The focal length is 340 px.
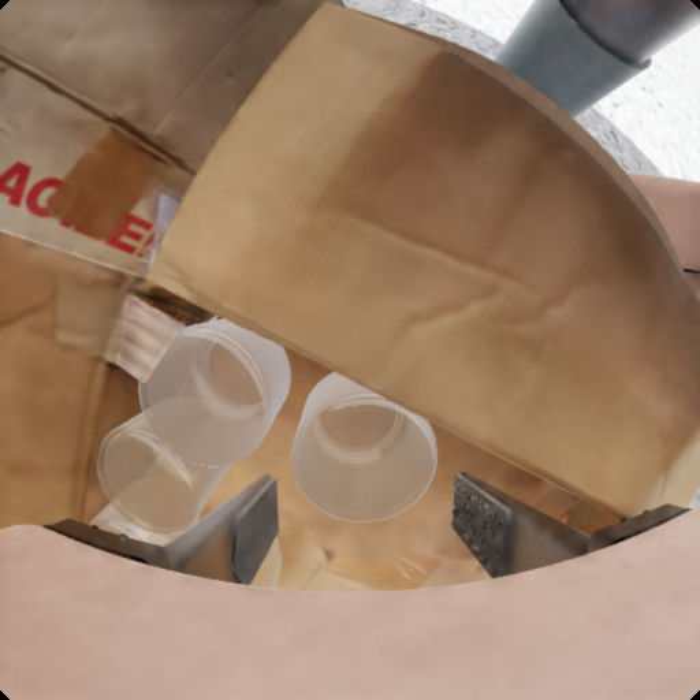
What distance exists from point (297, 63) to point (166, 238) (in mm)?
82

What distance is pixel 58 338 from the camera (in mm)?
91

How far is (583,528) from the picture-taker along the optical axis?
0.743 ft

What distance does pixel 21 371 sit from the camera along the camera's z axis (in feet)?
0.273

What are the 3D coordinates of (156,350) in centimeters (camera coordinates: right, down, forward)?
(-7.1, 0.0, 11.0)

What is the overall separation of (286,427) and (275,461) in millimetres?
25

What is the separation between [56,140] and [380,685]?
0.808ft

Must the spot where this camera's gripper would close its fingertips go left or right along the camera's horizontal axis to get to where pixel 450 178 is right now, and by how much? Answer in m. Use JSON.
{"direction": "right", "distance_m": 0.028}

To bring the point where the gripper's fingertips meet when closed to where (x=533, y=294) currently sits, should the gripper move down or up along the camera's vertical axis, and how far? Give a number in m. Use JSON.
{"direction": "up", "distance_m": 0.085}

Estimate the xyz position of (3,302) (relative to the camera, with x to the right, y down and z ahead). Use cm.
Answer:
(-11.8, -1.6, 7.0)

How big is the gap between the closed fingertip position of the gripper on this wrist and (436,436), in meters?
0.083

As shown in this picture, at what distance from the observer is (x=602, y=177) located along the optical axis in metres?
0.099

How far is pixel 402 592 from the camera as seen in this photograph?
0.030 meters

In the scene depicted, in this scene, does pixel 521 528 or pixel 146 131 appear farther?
pixel 146 131

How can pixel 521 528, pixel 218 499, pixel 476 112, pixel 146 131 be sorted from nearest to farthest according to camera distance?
1. pixel 521 528
2. pixel 476 112
3. pixel 146 131
4. pixel 218 499

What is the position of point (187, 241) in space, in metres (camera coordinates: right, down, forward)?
(-0.057, -0.038, 0.105)

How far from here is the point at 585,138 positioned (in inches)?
3.75

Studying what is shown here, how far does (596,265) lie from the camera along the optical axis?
0.109 meters

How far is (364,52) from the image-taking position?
0.295ft

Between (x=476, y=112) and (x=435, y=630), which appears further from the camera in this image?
(x=476, y=112)

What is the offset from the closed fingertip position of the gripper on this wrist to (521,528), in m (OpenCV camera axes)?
(0.039, -0.016, -0.055)

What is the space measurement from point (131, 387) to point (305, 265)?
0.106 meters

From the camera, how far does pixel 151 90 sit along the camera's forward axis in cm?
13.6

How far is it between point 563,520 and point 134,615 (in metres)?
0.310

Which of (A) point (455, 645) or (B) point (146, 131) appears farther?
(B) point (146, 131)

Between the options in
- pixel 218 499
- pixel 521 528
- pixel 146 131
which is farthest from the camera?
pixel 218 499

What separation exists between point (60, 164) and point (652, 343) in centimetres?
33.5
